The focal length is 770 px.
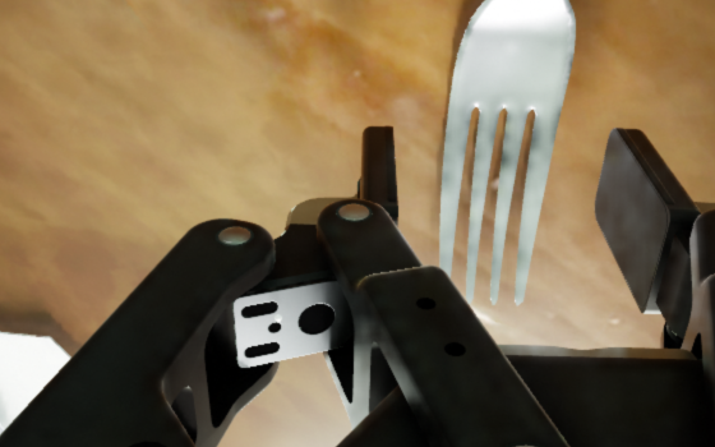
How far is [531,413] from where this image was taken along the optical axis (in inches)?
3.14

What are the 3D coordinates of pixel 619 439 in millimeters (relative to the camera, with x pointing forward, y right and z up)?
(86, 29, -24)

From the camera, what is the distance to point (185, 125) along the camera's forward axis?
0.182 m

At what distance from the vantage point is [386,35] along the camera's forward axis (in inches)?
6.75

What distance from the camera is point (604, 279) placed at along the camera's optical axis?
200 mm

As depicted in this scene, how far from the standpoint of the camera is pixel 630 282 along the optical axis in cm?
14.7

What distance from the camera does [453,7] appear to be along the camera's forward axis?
0.168 m

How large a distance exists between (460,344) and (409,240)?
0.351 feet

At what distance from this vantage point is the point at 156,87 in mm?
178

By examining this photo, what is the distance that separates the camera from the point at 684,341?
111mm

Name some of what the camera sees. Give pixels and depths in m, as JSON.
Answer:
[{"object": "silver fork", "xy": [535, 54], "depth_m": 0.170}]

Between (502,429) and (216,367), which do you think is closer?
(502,429)

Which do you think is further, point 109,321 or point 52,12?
point 52,12

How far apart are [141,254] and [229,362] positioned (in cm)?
8.5

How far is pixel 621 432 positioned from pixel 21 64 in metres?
0.151

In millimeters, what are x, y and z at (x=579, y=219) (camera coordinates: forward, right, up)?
(192, 55, 1)

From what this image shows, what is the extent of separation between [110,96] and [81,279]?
5.2 cm

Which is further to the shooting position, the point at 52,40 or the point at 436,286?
the point at 52,40
